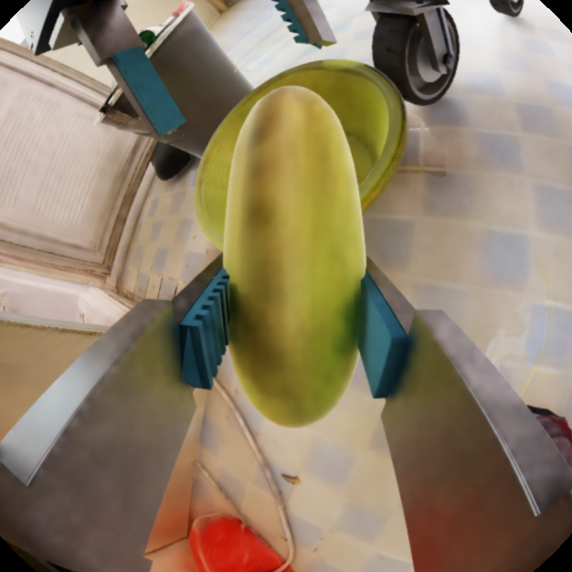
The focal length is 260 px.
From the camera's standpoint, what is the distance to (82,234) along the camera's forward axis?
554 millimetres

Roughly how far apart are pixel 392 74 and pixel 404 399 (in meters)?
0.346

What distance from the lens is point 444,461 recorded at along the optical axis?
0.023 metres

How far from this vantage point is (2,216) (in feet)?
1.146

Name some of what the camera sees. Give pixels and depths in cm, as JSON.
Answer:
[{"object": "cable", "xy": [275, 489], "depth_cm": 31.4}, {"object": "green squash", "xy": [291, 141], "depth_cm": 6.4}, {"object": "red plastic bag", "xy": [228, 552], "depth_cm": 28.5}]

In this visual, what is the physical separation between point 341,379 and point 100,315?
0.541m

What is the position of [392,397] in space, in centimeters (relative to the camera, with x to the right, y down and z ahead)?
(2.1, 2.2, 4.5)

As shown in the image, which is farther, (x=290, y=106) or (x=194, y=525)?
(x=194, y=525)

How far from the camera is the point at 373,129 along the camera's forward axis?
29.6 cm

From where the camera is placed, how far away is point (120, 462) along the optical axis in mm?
23

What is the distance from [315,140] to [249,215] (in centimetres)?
2.9

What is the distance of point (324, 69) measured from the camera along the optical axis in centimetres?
27.7

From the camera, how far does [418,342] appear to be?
37 mm

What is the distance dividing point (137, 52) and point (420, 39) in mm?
316

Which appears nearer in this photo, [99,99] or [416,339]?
[416,339]

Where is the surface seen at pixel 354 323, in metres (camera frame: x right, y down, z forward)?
(0.017, 0.009, 0.063)

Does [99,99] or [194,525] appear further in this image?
[99,99]

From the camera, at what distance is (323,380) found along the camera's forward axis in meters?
0.058
